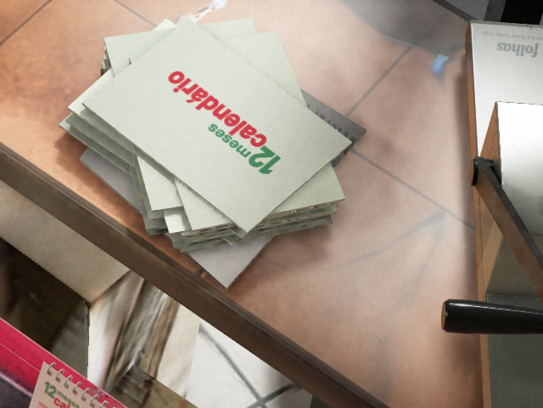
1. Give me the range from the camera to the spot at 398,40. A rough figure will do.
Roughly 2.1 m
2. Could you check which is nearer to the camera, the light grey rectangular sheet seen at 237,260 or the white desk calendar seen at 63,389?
The white desk calendar
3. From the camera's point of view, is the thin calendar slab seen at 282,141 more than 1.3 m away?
Yep
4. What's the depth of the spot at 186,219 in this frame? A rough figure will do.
Roughly 1.9 m
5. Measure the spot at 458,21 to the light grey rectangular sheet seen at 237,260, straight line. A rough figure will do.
Roughly 0.4 m
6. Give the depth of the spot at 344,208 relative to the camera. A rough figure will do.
Roughly 2.0 m
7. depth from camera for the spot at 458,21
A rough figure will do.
Roughly 2.1 m
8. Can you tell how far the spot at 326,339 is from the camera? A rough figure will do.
Roughly 1.9 m
